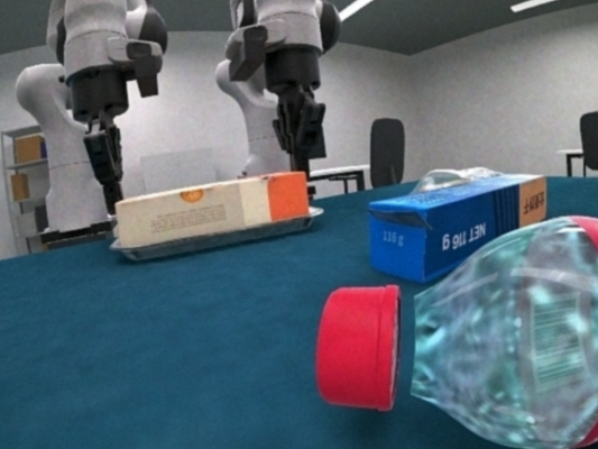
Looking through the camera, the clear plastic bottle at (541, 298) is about 0.05 meters away.
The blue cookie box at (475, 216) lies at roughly 0.19 meters from the camera.
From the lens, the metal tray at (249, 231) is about 0.35 meters away.
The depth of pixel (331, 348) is 0.06 meters.
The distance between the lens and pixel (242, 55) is 0.33 meters.
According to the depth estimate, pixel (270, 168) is 0.75 meters from the camera.
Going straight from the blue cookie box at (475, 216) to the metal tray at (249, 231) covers 0.23 meters.
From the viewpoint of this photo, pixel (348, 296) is 0.07 meters away.
